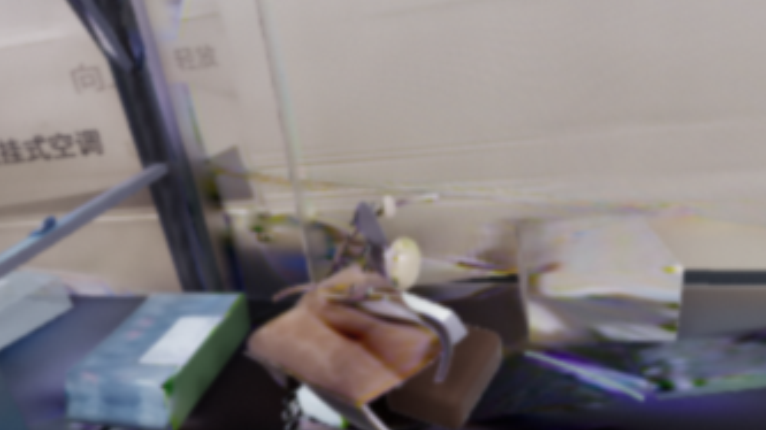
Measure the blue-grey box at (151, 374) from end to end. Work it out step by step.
Physical size: about 24.0 cm
Endpoints: (95, 425), (241, 294)
Apparent size = sqrt((241 - 95)^2 + (425 - 294)^2) = 196 px
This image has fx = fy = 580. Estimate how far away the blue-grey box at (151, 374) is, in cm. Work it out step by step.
Distance from the camera = focal length * physical size / apparent size = 580 * 24.0 / 196 = 71.0 cm
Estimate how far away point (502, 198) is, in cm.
83.5
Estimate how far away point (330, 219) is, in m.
0.840
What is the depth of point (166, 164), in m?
0.813
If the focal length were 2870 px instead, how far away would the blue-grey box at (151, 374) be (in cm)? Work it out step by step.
Distance from the camera = focal length * physical size / apparent size = 2870 * 24.0 / 196 = 351.4 cm
